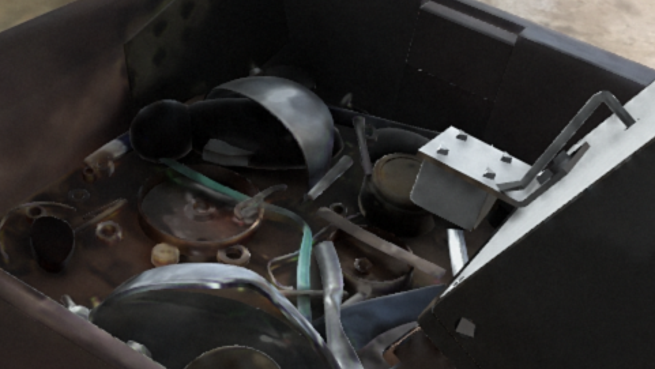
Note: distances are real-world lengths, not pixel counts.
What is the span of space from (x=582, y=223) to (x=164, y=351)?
0.631 ft

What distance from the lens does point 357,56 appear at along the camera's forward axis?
19.06 inches

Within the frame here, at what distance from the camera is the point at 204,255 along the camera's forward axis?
0.39 meters

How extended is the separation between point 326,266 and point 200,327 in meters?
0.07

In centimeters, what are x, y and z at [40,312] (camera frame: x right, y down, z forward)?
(-8.3, 3.7, 24.1)

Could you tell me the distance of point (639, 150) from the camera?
16.0 centimetres

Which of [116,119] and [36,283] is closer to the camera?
[36,283]

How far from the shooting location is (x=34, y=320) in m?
0.24

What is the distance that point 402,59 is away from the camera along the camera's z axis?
0.47 metres

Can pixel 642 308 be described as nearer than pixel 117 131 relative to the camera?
Yes

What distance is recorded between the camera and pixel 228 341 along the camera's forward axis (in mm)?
323

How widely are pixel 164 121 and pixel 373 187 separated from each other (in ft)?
0.36

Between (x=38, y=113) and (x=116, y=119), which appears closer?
(x=38, y=113)

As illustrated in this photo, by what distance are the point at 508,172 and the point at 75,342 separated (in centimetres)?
13.7

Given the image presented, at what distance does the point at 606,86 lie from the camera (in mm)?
411

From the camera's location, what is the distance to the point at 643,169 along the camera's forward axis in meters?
0.16

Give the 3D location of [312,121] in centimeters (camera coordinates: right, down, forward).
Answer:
(-0.7, -3.1, 41.5)
